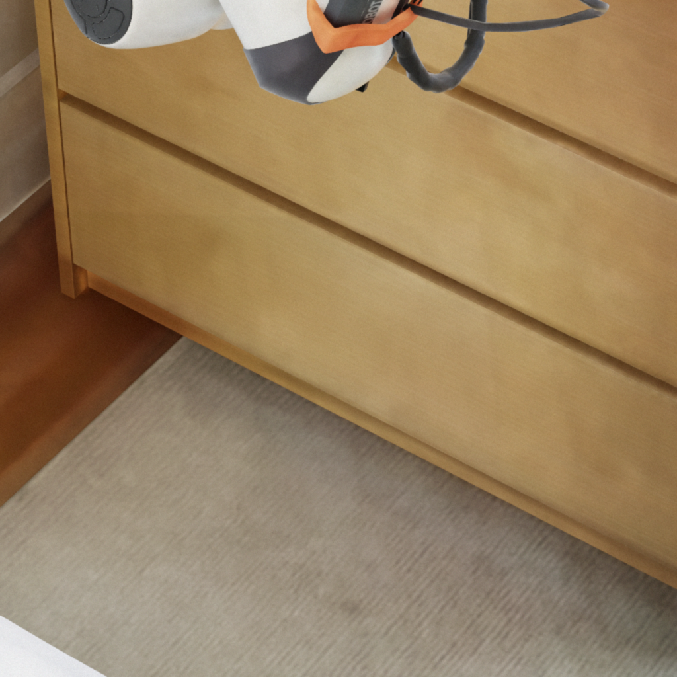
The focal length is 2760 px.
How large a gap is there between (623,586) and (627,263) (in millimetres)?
434

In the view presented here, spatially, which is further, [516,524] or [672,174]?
[516,524]

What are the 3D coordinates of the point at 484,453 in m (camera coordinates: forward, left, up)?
(2.575, -0.136, -0.107)

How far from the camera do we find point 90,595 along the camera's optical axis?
258.2 centimetres

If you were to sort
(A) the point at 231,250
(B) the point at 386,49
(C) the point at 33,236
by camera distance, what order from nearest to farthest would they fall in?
(B) the point at 386,49 < (A) the point at 231,250 < (C) the point at 33,236

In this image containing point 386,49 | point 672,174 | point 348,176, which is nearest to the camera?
point 386,49

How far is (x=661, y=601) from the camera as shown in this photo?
2599mm

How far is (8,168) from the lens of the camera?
2.862 meters

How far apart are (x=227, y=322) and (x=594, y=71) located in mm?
626

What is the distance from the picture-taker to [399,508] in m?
2.668

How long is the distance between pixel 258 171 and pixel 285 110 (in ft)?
0.313

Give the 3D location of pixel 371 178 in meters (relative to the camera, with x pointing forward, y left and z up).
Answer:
(2.420, -0.029, 0.141)

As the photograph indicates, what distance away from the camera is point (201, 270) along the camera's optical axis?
265.4 cm

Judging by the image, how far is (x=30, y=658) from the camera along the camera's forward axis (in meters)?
1.664

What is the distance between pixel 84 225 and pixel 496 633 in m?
0.575

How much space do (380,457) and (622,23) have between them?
2.325 feet

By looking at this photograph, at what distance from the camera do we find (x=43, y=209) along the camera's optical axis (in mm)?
2915

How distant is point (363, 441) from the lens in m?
2.724

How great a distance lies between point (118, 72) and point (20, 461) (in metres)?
0.410

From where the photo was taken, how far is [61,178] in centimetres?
269.4

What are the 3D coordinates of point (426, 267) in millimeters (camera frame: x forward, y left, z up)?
(2474, -79, 64)

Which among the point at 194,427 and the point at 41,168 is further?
the point at 41,168

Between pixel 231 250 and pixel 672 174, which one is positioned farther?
pixel 231 250
